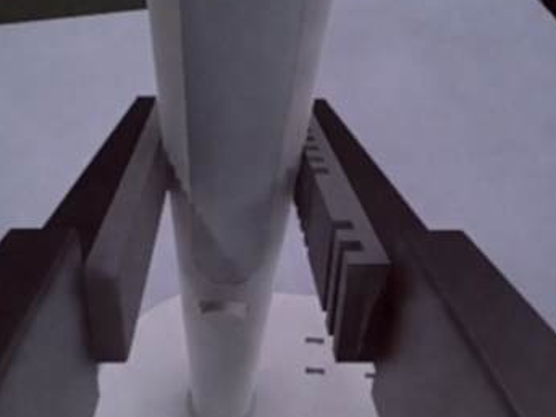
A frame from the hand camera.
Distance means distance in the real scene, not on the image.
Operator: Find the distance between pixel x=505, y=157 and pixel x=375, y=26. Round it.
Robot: 15 centimeters
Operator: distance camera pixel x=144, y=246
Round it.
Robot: 6 centimeters
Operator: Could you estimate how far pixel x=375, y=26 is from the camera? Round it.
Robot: 42 centimeters
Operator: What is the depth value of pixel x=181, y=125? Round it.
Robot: 6 centimeters
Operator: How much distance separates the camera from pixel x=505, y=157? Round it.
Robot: 35 centimeters
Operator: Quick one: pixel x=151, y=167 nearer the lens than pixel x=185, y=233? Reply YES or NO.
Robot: YES
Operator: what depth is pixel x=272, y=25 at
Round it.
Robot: 5 centimeters
